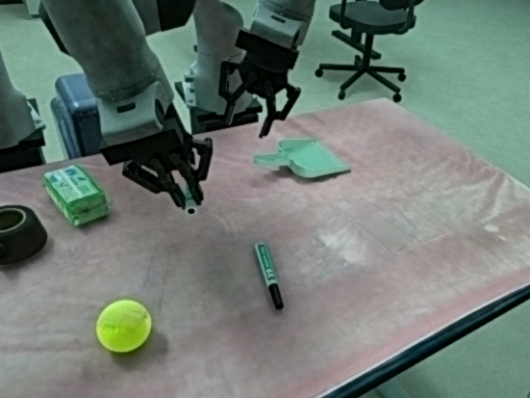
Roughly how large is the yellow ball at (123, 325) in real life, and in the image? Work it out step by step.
Actual size ≈ 6.5 cm
Endpoints: (123, 300), (123, 351)
Size in the image = 351 - 300 = 51 px
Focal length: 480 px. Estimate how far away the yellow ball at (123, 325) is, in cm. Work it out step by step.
Distance = focal length * actual size / size in the image = 480 * 6.5 / 51 = 61.2 cm
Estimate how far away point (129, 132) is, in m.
0.542
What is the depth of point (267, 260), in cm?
79.9
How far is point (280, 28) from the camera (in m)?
0.686
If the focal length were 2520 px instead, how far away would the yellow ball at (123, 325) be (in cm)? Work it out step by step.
Distance = focal length * actual size / size in the image = 2520 * 6.5 / 51 = 321.2 cm
